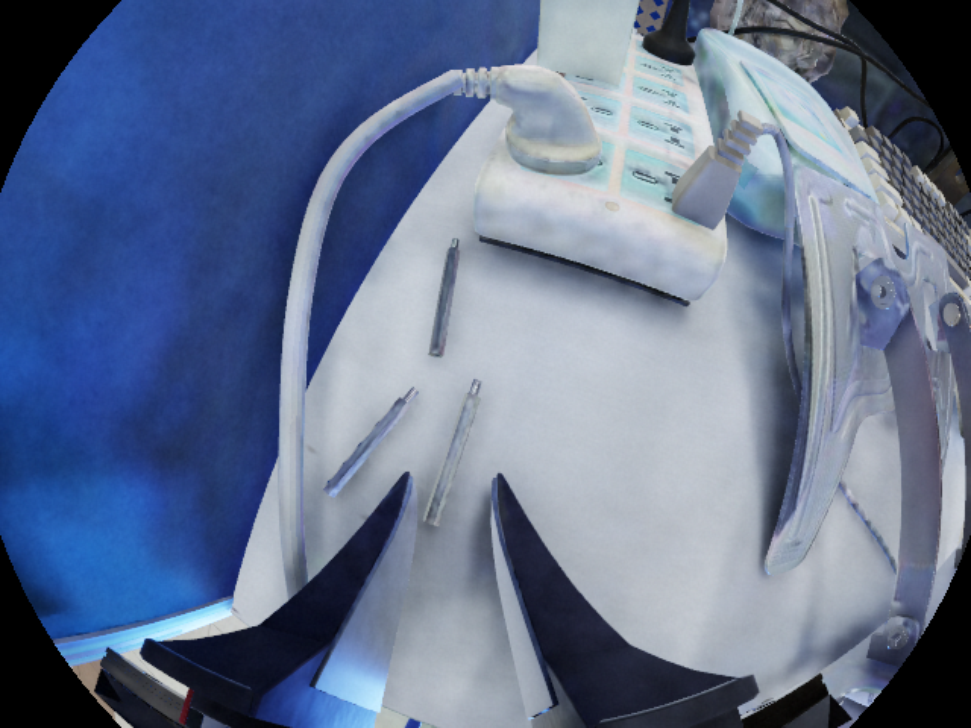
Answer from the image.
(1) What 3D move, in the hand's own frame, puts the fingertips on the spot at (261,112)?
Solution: The fingertips will meet the spot at (261,112) after a gripper-frame move of 0.043m to the left, 0.107m up and 0.008m forward.
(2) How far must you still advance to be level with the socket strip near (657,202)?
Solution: 0.046m.
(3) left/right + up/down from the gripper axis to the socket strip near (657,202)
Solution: It's 0.071m to the right and 0.081m up in the gripper's frame.
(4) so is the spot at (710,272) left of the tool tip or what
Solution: No
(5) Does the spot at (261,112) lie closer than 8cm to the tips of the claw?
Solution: No
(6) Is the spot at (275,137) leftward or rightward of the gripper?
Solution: I'm going with left.
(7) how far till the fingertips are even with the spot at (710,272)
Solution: 0.034m in the pointing direction.
